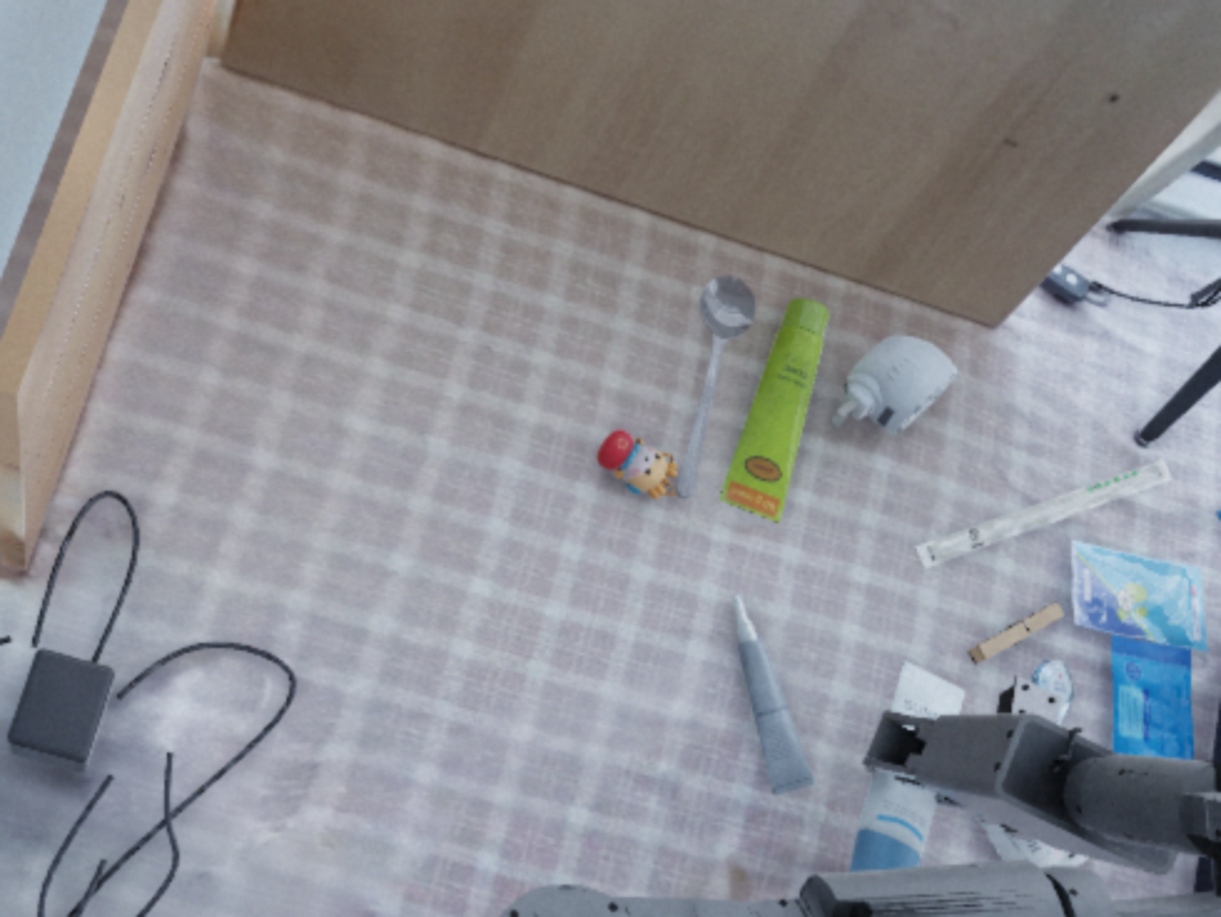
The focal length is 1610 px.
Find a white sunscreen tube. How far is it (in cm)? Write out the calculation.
Position in the image: (910, 816)
Edge pixels: (865, 801), (929, 825)
Apparent span = √((929 − 865)² + (825 − 801)²) = 68 px
Real span ≈ 4.0 cm
Distance from the camera = focal length × real span / apparent span = 1610 × 4.0 / 68 = 94.7 cm
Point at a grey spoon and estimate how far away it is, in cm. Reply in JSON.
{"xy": [731, 312], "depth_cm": 108.3}
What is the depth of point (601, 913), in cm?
59.5
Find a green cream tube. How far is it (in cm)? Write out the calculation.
Position in the image: (773, 427)
Edge pixels: (748, 510), (808, 331)
Apparent span = √((808 − 748)² + (510 − 331)²) = 189 px
Real span ≈ 12.6 cm
Distance from the camera = focal length × real span / apparent span = 1610 × 12.6 / 189 = 107.3 cm
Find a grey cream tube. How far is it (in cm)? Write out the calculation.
Position in the image: (786, 751)
Edge pixels: (756, 638), (794, 789)
Apparent span = √((794 − 756)² + (789 − 638)²) = 156 px
Real span ≈ 9.5 cm
Distance from the camera = focal length × real span / apparent span = 1610 × 9.5 / 156 = 98.0 cm
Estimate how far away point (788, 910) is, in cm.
60.1
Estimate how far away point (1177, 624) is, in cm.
108.8
